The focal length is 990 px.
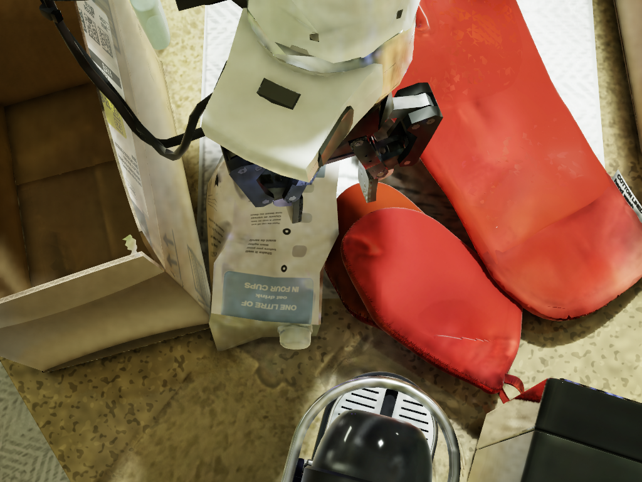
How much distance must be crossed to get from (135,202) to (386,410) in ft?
0.952

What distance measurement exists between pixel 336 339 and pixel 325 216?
112mm

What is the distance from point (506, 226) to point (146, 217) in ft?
1.055

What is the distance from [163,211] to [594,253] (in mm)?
364

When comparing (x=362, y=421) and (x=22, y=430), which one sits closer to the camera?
(x=362, y=421)

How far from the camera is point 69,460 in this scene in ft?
2.791

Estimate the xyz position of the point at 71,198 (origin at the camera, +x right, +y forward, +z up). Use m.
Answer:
(-0.228, 0.907, 0.039)

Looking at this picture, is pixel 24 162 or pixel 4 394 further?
pixel 4 394

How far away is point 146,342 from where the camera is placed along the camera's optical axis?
866 mm

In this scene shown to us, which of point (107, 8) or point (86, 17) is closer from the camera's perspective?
point (86, 17)

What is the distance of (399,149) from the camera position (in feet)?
2.171

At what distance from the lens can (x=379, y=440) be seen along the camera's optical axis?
62.1cm

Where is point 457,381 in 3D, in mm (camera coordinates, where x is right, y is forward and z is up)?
(118, 857, -121)

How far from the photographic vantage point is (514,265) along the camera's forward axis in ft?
2.724

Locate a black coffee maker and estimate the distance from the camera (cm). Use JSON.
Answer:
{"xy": [390, 425], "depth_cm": 62.8}

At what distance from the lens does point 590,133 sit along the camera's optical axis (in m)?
0.907

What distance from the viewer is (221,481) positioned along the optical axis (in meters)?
0.842

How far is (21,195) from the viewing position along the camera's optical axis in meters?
0.910

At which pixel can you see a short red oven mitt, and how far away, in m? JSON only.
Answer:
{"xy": [440, 284], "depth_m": 0.817}
